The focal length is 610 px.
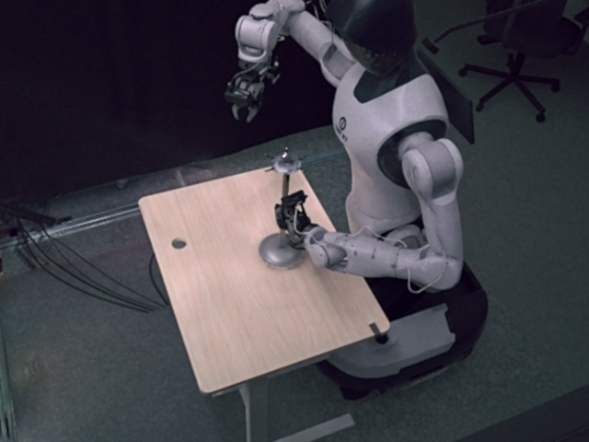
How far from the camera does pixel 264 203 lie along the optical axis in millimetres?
2195

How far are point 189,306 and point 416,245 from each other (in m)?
0.746

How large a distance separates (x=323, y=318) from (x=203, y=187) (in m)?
0.692

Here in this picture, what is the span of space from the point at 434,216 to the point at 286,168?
0.437 meters

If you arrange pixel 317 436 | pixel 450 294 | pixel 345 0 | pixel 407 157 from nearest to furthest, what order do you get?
pixel 345 0 → pixel 407 157 → pixel 317 436 → pixel 450 294

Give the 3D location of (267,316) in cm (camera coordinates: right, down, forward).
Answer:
(-8.3, 29.2, 187.6)

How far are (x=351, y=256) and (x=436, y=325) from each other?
2.484 ft

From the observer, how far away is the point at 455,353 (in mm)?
2307

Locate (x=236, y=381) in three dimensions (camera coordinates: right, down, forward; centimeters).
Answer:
(-16.2, 45.3, 172.7)

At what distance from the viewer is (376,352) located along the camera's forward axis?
7.187 feet

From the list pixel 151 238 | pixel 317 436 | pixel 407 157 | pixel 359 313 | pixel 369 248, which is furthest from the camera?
pixel 317 436

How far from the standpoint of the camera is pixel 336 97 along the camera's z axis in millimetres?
1701

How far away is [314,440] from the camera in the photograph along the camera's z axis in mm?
2295

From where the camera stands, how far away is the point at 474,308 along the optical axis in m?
2.338

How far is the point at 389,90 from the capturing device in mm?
1545

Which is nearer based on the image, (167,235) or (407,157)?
(407,157)

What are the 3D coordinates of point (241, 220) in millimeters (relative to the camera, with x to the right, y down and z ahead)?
(-184, -2, 2135)

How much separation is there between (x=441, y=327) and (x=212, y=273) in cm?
89.1

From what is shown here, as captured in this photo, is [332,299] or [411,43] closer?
[411,43]

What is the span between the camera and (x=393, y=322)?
7.412 ft

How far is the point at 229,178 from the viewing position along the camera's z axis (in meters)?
2.273

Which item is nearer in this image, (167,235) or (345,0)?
(345,0)

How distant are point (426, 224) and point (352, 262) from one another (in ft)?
0.784
